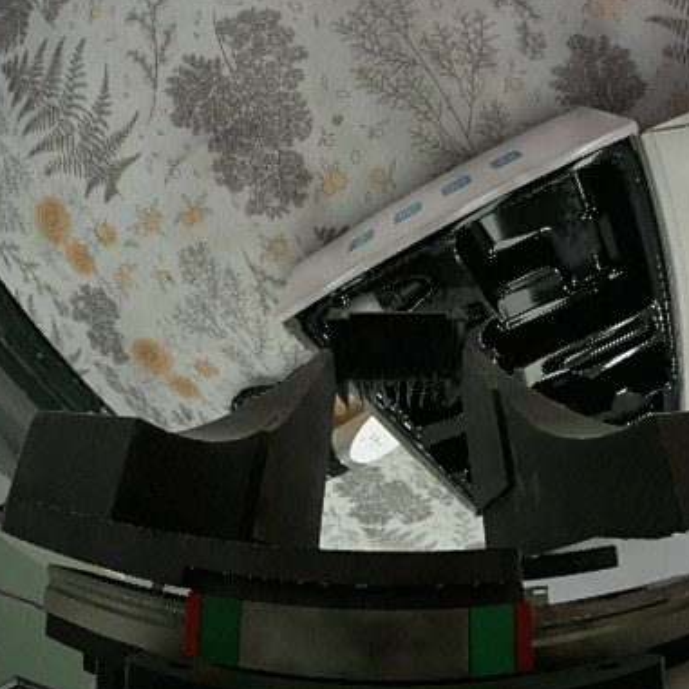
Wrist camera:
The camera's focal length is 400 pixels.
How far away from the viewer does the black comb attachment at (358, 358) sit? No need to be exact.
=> 14 cm.
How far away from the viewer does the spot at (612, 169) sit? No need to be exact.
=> 16 cm.
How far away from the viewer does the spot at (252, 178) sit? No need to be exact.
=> 23 cm.
